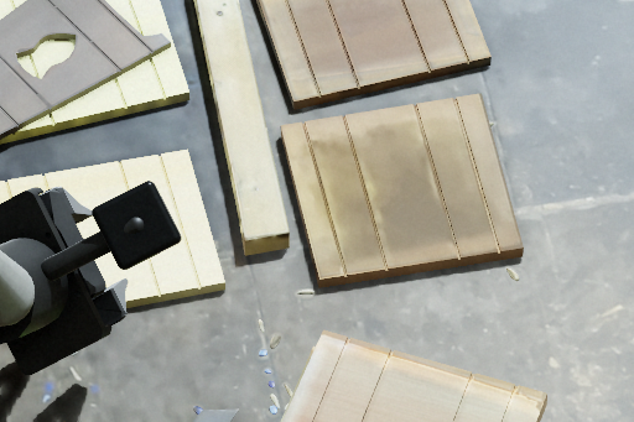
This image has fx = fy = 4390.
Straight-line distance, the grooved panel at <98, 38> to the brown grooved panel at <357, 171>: 0.20 m.
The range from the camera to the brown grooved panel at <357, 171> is 2.89 m.
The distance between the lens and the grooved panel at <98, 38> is 2.96 m.
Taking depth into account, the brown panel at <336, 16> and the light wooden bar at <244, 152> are 0.13 m apart.
